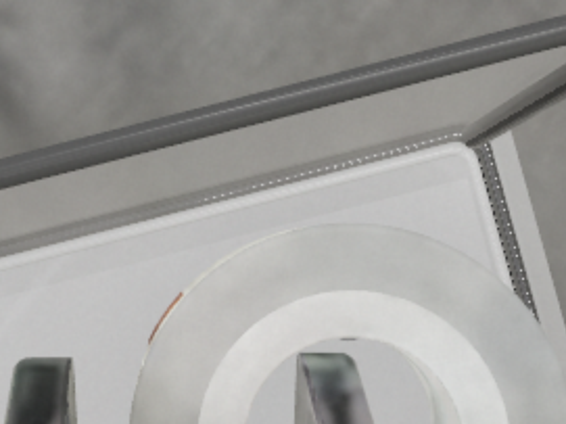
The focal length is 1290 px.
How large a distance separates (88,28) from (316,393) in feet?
0.21

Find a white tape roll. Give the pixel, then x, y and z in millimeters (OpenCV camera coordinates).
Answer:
(445, 326), at (19, 14, 157)

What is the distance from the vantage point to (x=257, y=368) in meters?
0.15

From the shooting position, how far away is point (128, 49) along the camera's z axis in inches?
6.96

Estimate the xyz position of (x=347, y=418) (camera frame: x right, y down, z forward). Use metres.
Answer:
(0.007, 0.022, 0.139)

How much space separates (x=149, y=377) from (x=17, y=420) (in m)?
0.02

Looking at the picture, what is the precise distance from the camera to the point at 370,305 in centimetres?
15.7

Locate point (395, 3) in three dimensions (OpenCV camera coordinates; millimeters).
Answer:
(16, -29, 181)

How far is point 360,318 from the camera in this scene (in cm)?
15.6

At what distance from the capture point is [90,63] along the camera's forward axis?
0.576 feet

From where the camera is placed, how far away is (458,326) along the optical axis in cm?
15.8

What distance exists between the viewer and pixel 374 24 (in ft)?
0.59

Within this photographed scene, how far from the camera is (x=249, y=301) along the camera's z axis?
0.15 metres
